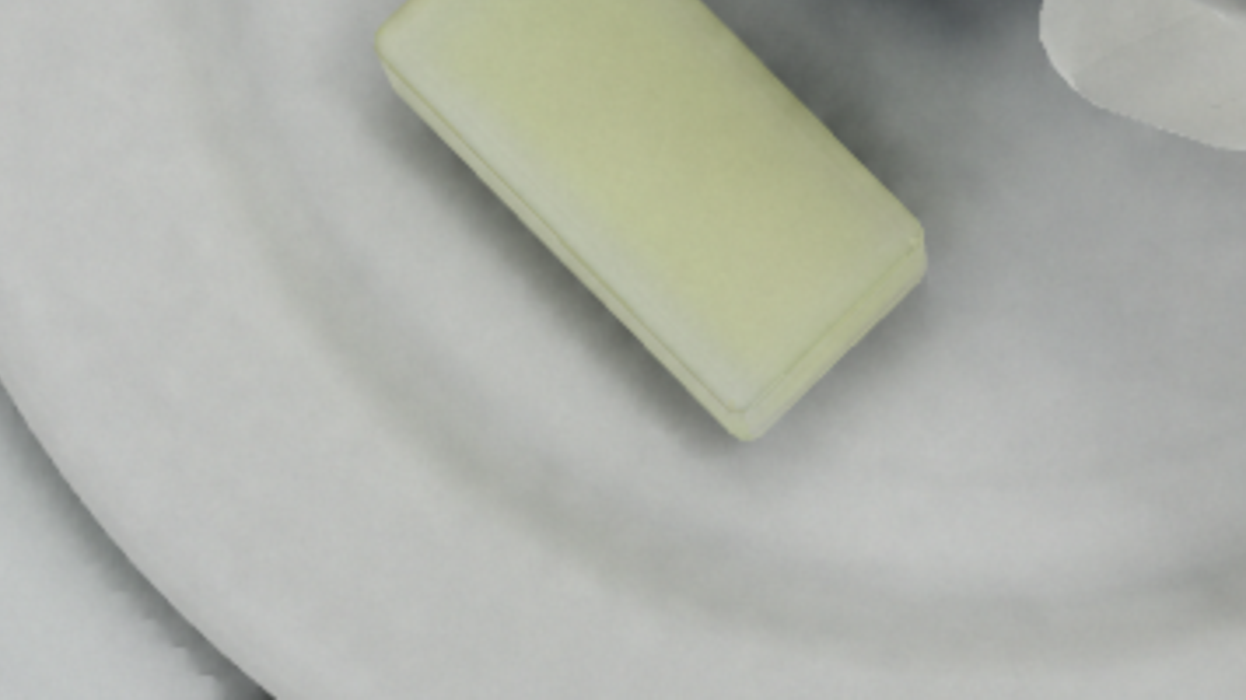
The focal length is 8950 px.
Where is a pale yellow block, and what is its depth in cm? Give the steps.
Position in the image: (565, 43)
Edges: (553, 248), (752, 52)
Size in pixels = sqrt((752 - 553)^2 + (248 - 52)^2) = 279 px
True size ≈ 2.1 cm
Depth = focal length * true size / size in pixels = 8950 * 2.1 / 279 = 67.4 cm
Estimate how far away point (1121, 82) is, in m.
0.581
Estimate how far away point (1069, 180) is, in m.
0.684
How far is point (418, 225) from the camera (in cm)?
68.5
